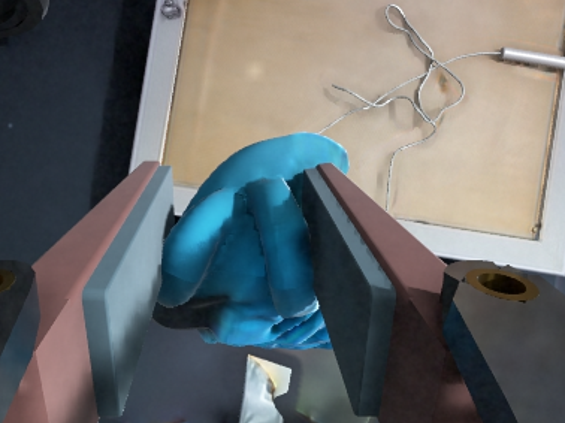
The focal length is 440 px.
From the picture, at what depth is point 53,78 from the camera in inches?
12.91

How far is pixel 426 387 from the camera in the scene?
0.046 m

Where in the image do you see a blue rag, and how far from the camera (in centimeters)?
(242, 253), 10.1 centimeters

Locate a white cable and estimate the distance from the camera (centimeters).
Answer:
[556, 62], 31.7 centimeters

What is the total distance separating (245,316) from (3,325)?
3.27 inches

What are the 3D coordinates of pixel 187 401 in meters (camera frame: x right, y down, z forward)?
(-0.075, 0.147, 0.337)

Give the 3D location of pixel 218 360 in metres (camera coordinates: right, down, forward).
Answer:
(-0.051, 0.116, 0.339)

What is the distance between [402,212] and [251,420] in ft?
0.631

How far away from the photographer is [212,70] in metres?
0.305

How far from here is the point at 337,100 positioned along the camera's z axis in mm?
313

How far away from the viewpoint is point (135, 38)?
0.335 meters

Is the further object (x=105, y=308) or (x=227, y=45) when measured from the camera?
(x=227, y=45)

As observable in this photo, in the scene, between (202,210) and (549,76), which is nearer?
(202,210)

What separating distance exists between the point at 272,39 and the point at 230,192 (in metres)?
0.239

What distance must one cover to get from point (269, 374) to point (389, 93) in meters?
0.223

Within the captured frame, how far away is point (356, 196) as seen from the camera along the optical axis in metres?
0.084

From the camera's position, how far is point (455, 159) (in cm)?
32.0

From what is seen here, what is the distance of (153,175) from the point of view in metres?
0.095

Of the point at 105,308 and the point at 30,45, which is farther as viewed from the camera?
the point at 30,45
